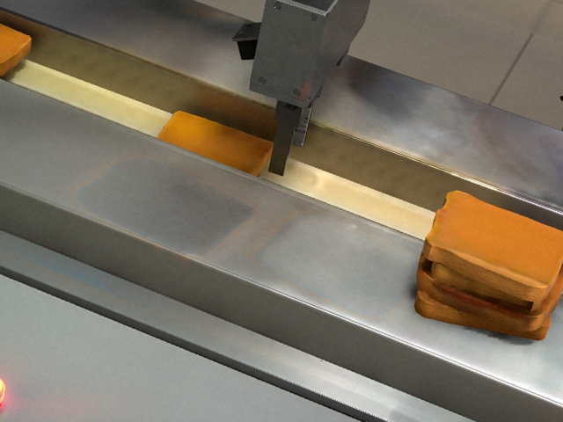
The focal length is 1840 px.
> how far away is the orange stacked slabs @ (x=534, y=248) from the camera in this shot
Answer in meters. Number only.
1.22
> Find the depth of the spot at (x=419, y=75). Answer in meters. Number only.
3.11
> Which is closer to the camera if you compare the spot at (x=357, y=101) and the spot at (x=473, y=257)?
spot at (x=473, y=257)
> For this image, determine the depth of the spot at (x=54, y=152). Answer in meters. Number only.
1.30
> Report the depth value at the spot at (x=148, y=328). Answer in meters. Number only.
1.23
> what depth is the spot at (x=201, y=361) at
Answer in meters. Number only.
1.21
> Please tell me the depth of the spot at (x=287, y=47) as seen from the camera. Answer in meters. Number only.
1.24
